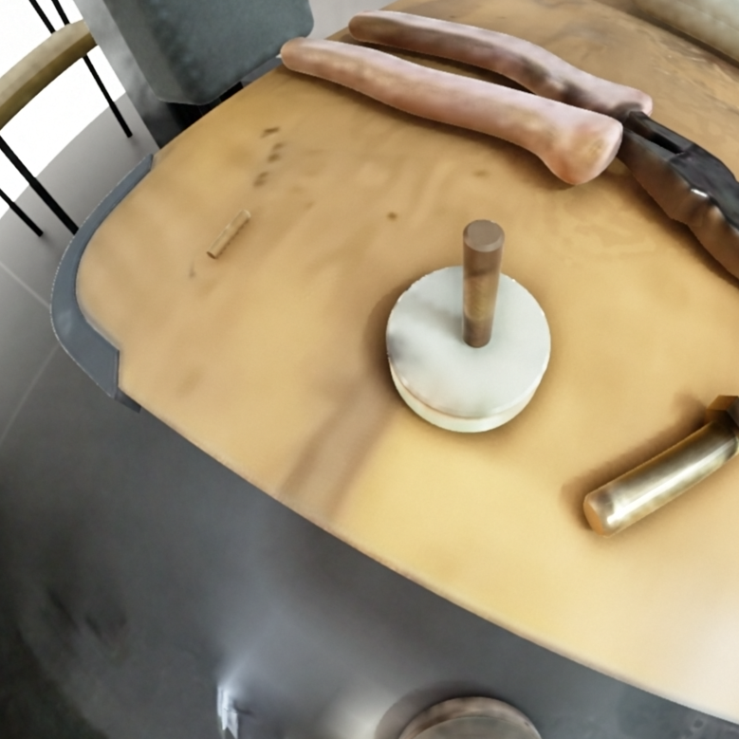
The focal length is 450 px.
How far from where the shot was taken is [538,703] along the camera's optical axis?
1.404 ft

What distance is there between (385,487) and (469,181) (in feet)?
0.272

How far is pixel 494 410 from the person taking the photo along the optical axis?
0.241 feet

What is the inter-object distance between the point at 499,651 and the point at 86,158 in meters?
1.681

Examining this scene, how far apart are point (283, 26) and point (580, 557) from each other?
1.526ft

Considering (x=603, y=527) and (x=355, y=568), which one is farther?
(x=355, y=568)

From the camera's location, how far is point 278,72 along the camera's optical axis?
15.8cm

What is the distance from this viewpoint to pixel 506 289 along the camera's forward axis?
3.29 inches

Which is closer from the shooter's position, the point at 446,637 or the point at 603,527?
the point at 603,527

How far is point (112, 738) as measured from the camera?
459 millimetres

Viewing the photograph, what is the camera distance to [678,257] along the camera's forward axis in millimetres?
93

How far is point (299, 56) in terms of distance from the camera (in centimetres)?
14.0

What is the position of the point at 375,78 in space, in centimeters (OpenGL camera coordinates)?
(0.1, 9.2, -12.0)

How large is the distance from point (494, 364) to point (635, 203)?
0.073 meters

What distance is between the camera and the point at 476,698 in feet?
1.442

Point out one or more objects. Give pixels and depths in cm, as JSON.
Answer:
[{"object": "white plastic housing", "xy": [690, 15], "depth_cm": 13.7}, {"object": "yellow-brown chair", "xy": [59, 50], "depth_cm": 55.7}, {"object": "white disc", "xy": [444, 340], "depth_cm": 8.0}, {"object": "pink handled pliers", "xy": [705, 199], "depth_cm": 8.2}, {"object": "brass bolt", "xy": [717, 450], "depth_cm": 6.5}]

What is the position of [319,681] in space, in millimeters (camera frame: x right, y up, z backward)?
(-70, -410, -484)

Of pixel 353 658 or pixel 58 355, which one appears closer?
pixel 353 658
